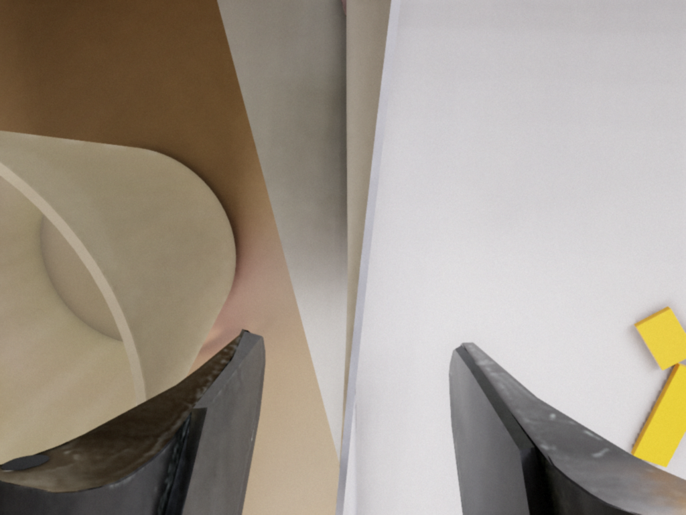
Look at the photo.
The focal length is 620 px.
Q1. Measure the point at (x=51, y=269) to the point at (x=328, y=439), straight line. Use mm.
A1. 380

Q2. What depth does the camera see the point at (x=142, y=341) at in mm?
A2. 376

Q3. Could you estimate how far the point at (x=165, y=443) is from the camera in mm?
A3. 85

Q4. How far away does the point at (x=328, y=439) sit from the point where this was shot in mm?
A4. 746

